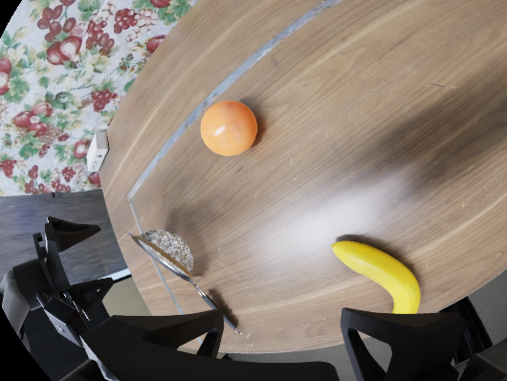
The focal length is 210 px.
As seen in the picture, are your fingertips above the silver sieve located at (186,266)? No
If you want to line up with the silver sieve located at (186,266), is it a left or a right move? Left
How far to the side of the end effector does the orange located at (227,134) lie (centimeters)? Left by 6 centimeters
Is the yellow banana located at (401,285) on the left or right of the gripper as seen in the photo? Right
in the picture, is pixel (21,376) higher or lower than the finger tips Lower
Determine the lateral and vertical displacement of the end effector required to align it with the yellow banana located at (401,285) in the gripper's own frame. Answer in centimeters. Right by 14 centimeters, down by 3 centimeters
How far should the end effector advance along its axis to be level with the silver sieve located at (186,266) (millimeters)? Around 211 millimeters
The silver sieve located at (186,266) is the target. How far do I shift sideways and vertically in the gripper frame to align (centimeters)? Left by 16 centimeters, down by 4 centimeters
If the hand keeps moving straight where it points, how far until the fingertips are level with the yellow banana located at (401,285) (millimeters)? Around 91 millimeters
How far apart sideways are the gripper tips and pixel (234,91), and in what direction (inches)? Left by 3 inches
